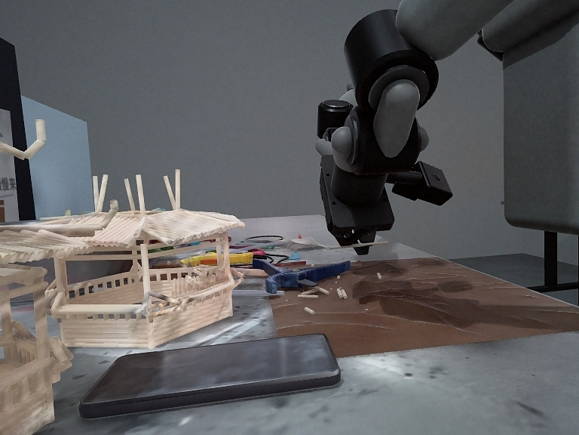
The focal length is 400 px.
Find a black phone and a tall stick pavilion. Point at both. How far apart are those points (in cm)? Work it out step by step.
Black phone: pixel (168, 388), depth ≈ 26.3 cm
Tall stick pavilion: pixel (26, 391), depth ≈ 22.2 cm
Gap across the image ≈ 6.3 cm
Depth gap = 26.3 - 22.2 = 4.1 cm
Total distance = √(gap across the image² + depth gap²) = √(6.3² + 4.1²) = 7.5 cm
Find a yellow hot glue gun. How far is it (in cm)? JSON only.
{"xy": [243, 260], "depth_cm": 75.0}
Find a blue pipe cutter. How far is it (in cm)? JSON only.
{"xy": [298, 275], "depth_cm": 54.4}
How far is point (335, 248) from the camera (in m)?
0.53
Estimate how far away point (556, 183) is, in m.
0.53
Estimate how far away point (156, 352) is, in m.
0.32
